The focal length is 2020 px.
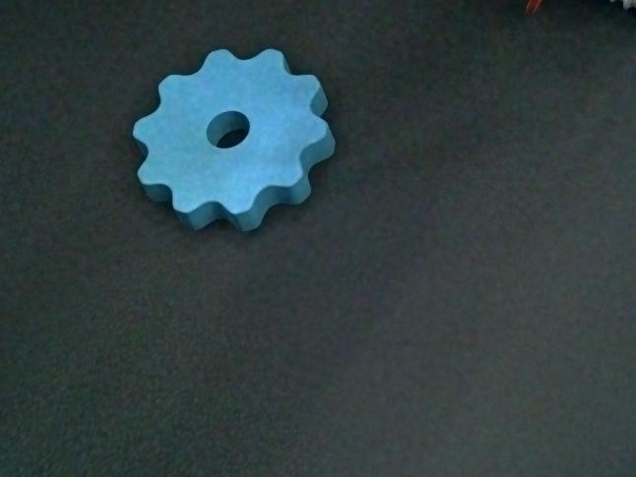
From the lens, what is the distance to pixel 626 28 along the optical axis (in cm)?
52.1

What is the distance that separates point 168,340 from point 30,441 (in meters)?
0.042

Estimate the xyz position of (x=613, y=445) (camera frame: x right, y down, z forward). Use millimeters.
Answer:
(68, 47, 462)

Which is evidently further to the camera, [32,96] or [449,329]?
[32,96]

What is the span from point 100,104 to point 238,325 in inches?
3.32

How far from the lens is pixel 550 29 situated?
1.726 ft

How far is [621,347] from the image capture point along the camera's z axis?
474 millimetres

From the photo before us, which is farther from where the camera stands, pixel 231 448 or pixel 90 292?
pixel 90 292

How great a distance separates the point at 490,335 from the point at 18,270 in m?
0.128

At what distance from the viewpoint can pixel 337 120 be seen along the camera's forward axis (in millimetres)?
527

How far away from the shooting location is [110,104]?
54.8cm

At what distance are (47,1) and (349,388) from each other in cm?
16.0

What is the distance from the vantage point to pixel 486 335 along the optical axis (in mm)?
484

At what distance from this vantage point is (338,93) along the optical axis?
532mm

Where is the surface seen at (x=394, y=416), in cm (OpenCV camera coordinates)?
(1.8, 4.2, 47.9)

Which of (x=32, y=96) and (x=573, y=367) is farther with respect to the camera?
(x=32, y=96)

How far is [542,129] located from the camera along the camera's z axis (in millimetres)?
511
